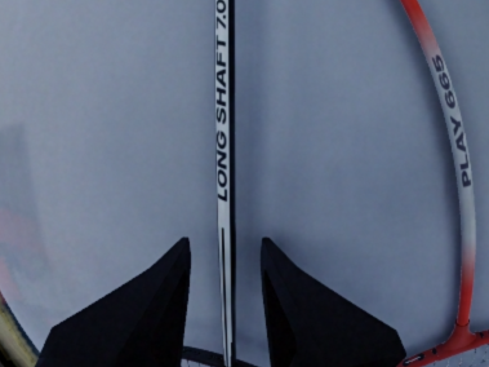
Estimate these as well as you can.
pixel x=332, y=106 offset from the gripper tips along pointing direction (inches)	0.5
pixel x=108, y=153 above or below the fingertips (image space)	above
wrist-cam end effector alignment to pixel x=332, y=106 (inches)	right 1.8, then up 2.4
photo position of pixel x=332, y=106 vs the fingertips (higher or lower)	higher
